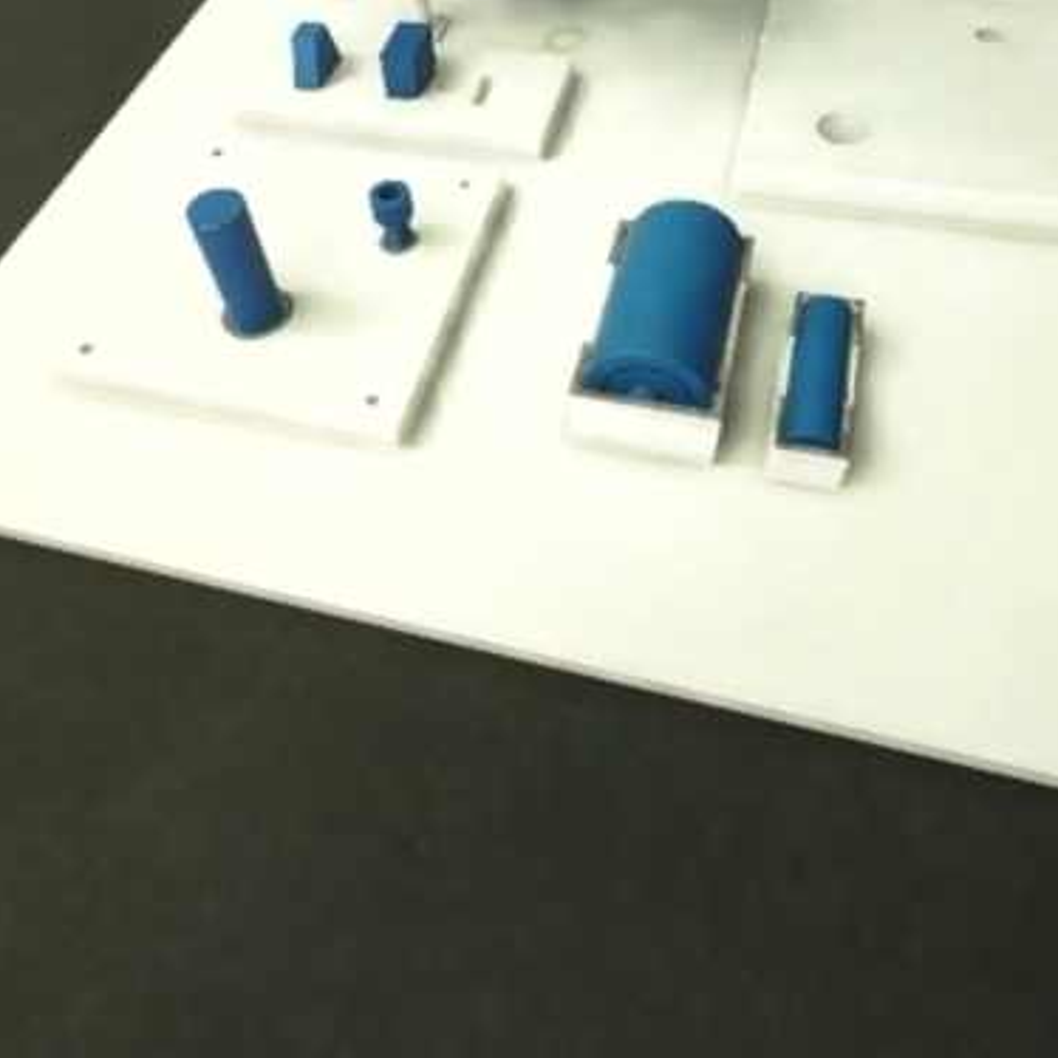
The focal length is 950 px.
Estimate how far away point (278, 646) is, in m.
0.237
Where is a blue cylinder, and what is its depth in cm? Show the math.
Pixel: (216, 230)
Edge pixels: (207, 189), (267, 330)
Span in the image = sqrt((267 - 207)^2 + (330 - 189)^2) = 153 px
True span: about 4.3 cm
Depth = focal length * true span / span in the image = 950 * 4.3 / 153 = 26.7 cm
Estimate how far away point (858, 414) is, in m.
0.255
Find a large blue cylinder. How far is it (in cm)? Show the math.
Pixel: (683, 315)
Edge pixels: (611, 289), (729, 313)
Span in the image = sqrt((729 - 611)^2 + (313 - 289)^2) = 120 px
True span: about 3.1 cm
Depth = focal length * true span / span in the image = 950 * 3.1 / 120 = 24.5 cm
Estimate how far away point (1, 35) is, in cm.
41.3
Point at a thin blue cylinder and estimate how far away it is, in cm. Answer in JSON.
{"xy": [816, 360], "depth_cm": 24.8}
